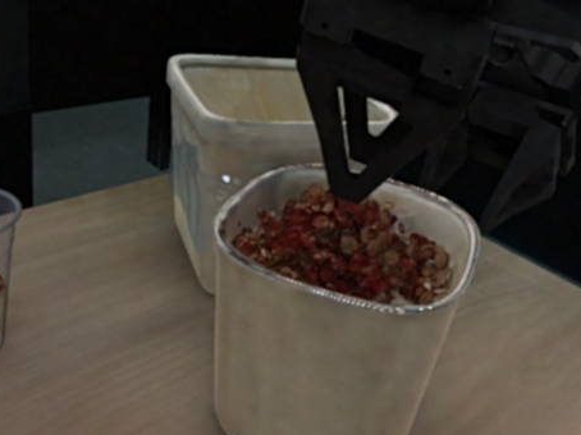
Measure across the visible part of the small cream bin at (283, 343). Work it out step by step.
Physical span ≈ 12.0 cm
Edge pixels: (215, 345), (422, 396)
Span in the image = √((422 - 215)² + (396 - 345)²) = 213 px
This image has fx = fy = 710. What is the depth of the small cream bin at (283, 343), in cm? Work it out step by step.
Depth = focal length · physical span / span in the image = 710 · 12.0 / 213 = 40.0 cm
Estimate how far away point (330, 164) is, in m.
0.307
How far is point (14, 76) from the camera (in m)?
0.811
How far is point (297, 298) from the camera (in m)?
0.356
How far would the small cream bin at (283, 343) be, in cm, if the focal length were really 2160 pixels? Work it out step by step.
Depth = focal length · physical span / span in the image = 2160 · 12.0 / 213 = 121.7 cm
